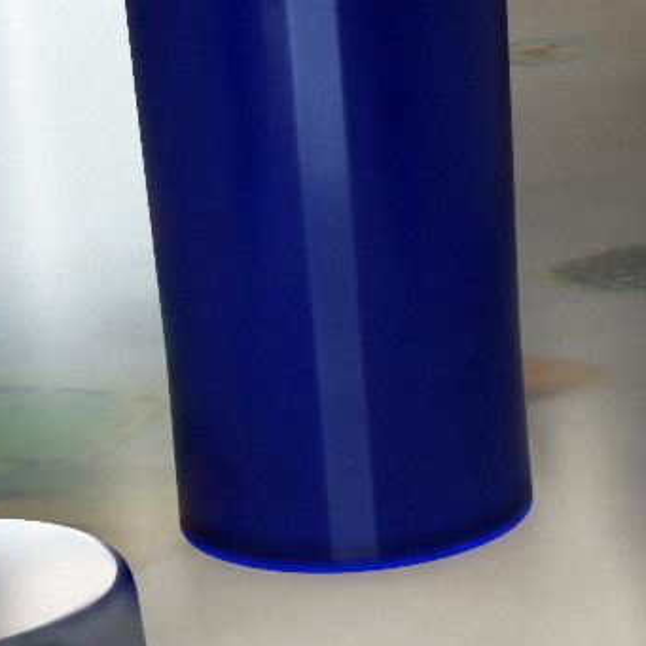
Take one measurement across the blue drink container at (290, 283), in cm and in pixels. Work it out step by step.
True span ≈ 6.8 cm
Opposite edges: (159, 291), (516, 271)
Span in the image = √((516 − 159)² + (291 − 271)²) = 358 px
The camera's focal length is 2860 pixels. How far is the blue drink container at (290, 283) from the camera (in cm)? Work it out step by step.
Distance = focal length × true span / span in the image = 2860 × 6.8 / 358 = 54.3 cm
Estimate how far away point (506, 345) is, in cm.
55.2
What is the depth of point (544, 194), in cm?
79.5
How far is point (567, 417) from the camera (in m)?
0.619
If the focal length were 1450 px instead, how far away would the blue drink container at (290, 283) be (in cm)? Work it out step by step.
Distance = focal length × true span / span in the image = 1450 × 6.8 / 358 = 27.5 cm
